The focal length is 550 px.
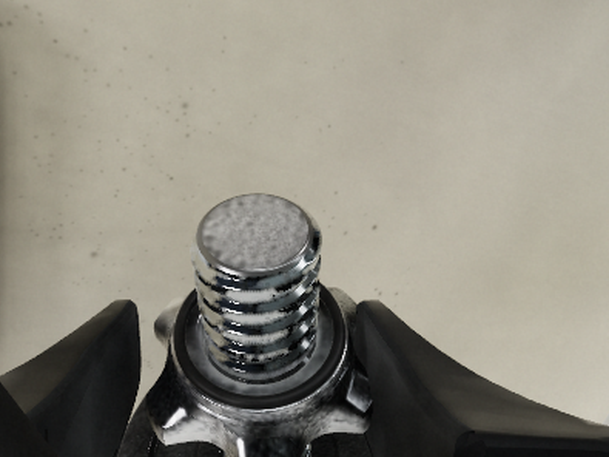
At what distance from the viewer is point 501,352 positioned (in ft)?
1.638

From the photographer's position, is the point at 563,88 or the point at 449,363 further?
the point at 563,88

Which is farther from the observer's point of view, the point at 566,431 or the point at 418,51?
the point at 418,51

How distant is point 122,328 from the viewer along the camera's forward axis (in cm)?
11.7

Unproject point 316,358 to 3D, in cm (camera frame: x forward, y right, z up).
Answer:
(11.5, 0.2, -2.7)

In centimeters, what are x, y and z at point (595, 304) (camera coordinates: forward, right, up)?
(55.3, 27.8, -7.2)

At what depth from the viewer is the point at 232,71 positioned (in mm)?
241

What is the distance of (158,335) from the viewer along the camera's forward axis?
13.1cm

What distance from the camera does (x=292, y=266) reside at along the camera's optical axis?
0.094 metres

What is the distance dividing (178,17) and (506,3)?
193 millimetres

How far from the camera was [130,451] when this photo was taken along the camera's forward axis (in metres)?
0.165

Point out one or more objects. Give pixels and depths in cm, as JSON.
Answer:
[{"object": "silver star nut", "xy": [261, 446], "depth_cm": 10.8}, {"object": "silver dumbbell bar", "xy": [265, 331], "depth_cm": 10.1}]

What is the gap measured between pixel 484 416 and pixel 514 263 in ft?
1.280

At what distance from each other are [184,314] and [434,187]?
0.847ft

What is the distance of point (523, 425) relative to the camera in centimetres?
7.3

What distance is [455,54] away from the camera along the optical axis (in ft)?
1.010

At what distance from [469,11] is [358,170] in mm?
104
